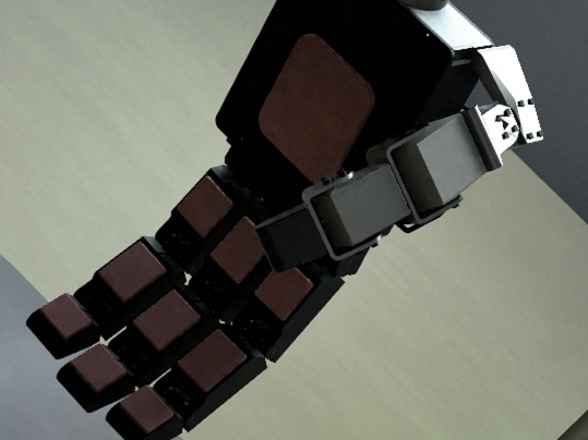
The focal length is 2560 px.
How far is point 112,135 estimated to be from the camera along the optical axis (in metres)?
3.014

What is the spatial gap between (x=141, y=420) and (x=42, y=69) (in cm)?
175.7

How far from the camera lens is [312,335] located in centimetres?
288.8

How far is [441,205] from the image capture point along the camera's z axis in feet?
4.048

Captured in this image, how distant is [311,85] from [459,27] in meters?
0.086

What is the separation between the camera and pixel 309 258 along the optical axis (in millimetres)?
1223

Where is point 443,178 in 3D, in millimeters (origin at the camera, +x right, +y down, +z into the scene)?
(72, -20, 1237)

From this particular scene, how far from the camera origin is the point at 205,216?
4.546ft

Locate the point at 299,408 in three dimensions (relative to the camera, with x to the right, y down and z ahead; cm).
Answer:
(0.6, 20.5, 277.7)

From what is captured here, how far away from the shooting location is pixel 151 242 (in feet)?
4.581

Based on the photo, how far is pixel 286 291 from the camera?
1.357 m

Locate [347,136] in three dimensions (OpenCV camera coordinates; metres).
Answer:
(0.027, -0.043, 1.308)

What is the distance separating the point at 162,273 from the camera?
138.3 cm

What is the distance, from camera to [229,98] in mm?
1361

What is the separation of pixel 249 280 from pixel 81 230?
149.1cm

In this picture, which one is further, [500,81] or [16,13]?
[16,13]

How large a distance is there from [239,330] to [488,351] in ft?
5.463

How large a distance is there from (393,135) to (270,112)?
113mm

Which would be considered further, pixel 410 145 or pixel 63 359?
pixel 63 359

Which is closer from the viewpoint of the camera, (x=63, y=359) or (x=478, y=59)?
(x=478, y=59)

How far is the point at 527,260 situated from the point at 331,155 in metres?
1.908

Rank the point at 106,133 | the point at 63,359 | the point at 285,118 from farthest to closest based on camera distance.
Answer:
the point at 106,133 > the point at 63,359 > the point at 285,118

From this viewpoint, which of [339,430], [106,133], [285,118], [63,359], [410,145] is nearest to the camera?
[410,145]
